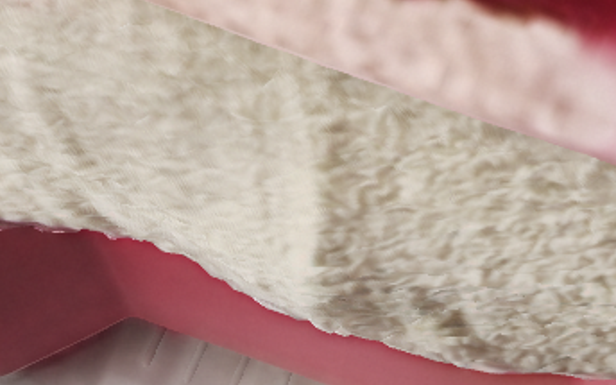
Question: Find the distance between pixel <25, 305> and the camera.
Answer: 32.4 inches

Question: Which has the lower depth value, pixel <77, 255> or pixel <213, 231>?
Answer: pixel <213, 231>

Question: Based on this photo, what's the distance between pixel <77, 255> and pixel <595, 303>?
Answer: 11.7 inches

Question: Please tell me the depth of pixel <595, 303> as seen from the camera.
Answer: 20.7 inches

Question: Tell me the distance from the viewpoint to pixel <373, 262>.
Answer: 20.8 inches

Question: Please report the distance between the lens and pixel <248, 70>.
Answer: 19.9 inches

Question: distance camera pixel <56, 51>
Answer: 20.3 inches

